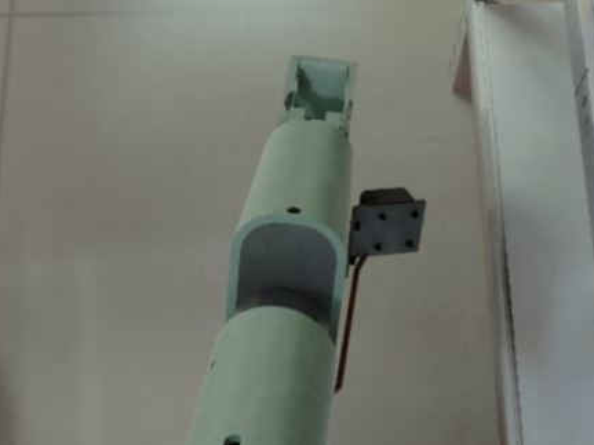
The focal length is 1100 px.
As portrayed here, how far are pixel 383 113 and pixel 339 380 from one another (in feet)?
3.80

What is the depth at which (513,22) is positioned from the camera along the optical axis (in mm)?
1332

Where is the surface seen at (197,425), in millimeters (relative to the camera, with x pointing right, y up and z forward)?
(-32, -65, 361)

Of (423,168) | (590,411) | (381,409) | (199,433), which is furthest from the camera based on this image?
(423,168)

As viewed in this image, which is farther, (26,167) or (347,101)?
(26,167)

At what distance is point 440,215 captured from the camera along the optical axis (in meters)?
1.53

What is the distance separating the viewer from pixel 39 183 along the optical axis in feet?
5.10

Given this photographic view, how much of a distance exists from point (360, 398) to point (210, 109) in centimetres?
46.5

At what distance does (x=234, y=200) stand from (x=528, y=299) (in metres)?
0.48

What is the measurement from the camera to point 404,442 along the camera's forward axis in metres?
1.43

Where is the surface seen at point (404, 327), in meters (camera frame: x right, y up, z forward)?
(0.143, -0.139, 1.479)

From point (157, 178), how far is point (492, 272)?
0.54 m

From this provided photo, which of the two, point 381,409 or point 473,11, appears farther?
point 381,409

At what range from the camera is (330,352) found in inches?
15.83

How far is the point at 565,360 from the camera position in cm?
119.8

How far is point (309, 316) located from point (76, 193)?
118.1cm

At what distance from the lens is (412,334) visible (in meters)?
1.48

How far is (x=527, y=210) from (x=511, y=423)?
0.790ft

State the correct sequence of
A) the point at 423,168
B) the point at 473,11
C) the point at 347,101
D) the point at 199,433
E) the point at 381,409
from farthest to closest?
the point at 423,168 → the point at 381,409 → the point at 473,11 → the point at 347,101 → the point at 199,433

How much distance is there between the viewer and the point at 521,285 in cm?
122.5

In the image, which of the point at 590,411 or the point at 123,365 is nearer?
the point at 590,411

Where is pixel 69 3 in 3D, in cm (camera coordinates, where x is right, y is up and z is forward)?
(-34.4, 33.1, 165.0)

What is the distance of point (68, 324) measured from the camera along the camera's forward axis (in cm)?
148.9
